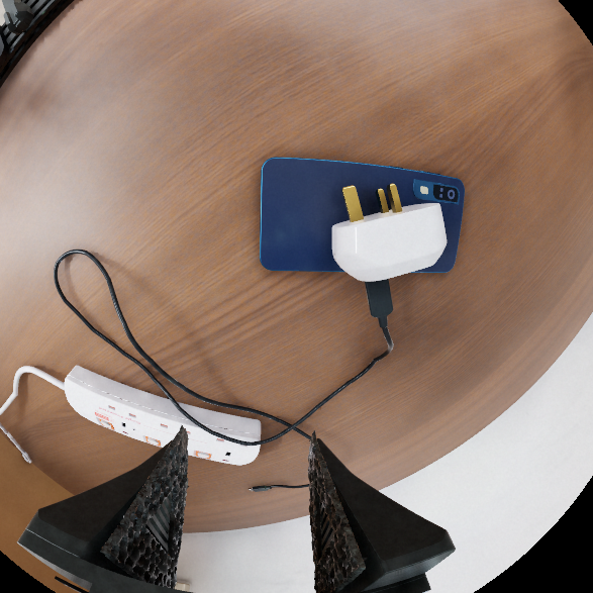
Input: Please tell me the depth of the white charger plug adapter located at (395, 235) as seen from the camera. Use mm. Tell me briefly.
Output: 130 millimetres or so.
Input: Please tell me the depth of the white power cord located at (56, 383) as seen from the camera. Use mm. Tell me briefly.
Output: 200 millimetres or so.
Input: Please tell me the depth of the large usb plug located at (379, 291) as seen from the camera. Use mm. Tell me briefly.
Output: 165 millimetres or so.
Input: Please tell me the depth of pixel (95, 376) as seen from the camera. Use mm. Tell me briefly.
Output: 211 millimetres or so.
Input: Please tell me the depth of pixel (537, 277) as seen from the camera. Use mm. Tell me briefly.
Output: 230 millimetres or so.
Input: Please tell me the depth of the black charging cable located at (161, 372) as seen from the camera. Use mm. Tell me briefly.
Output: 180 millimetres or so.
